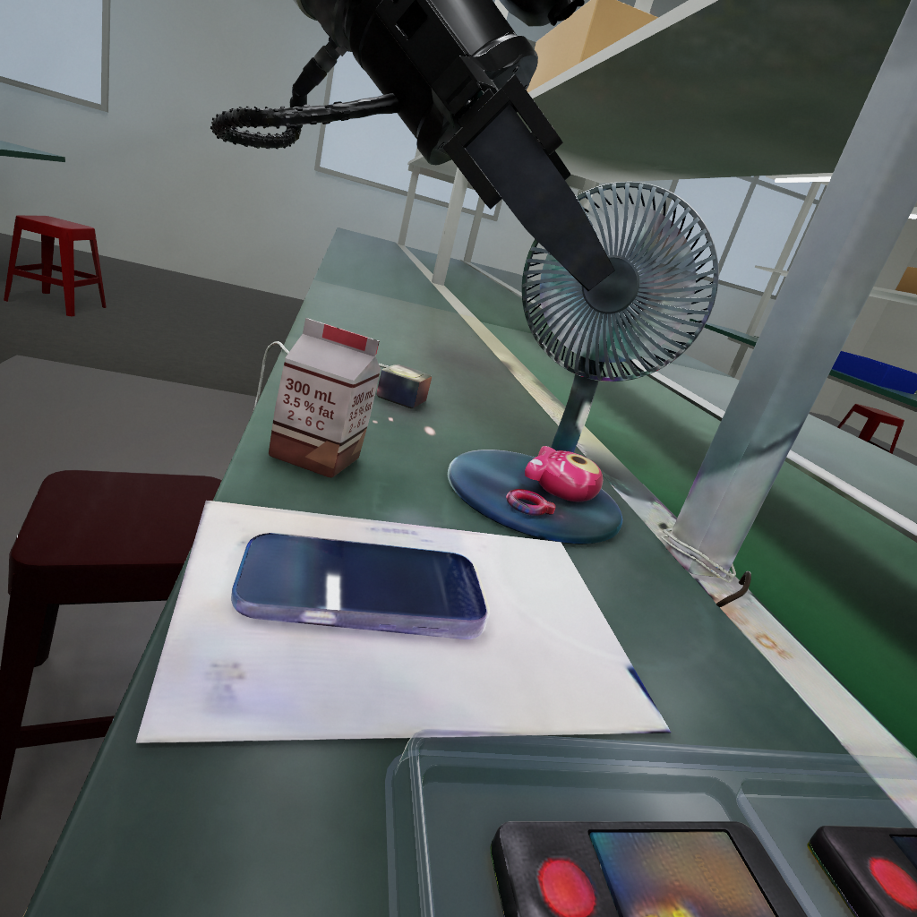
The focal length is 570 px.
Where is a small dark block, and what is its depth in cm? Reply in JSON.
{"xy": [399, 384], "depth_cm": 73.8}
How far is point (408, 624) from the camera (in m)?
0.342
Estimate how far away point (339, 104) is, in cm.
25.7
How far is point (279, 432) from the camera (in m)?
0.508
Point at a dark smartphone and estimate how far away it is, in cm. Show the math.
Position in the image: (354, 586)
Endpoints: (237, 573), (486, 597)
Apparent size = √((486 − 237)² + (597 − 573)²) = 250 px
Actual size ≈ 15.6 cm
Distance = focal length × actual size ÷ apparent size = 570 × 15.6 ÷ 250 = 35.6 cm
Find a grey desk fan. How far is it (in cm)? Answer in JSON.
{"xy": [641, 319], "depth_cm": 53.6}
